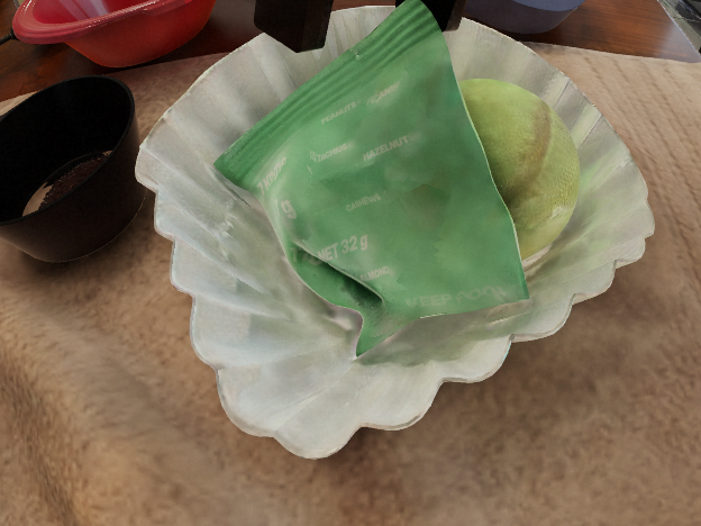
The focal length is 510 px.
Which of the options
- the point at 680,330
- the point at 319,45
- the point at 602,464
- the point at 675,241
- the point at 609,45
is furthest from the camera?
the point at 609,45

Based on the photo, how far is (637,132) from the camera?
21.6cm

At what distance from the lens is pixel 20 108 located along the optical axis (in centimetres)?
19.4

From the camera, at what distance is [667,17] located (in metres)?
0.302

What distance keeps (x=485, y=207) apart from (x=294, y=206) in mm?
55

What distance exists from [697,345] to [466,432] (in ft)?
0.317

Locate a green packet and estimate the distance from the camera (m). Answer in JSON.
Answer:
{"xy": [406, 173], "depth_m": 0.129}

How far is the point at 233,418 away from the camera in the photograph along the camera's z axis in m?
0.113

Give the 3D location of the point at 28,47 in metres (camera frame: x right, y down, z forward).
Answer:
(-0.236, -0.161, 0.300)

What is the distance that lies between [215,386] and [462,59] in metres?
0.144

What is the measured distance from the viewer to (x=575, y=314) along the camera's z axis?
0.169 m

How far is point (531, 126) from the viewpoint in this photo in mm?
133

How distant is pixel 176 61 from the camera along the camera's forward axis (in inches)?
10.28

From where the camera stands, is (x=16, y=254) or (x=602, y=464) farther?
(x=16, y=254)

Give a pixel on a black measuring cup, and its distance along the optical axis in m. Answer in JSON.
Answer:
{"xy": [65, 129], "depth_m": 0.212}

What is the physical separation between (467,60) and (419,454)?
0.453ft

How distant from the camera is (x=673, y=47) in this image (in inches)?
10.93

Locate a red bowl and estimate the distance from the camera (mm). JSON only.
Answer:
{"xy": [116, 26], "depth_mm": 222}

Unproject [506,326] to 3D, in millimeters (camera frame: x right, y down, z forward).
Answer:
(45, 18, 141)

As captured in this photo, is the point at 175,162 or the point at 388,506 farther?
the point at 175,162
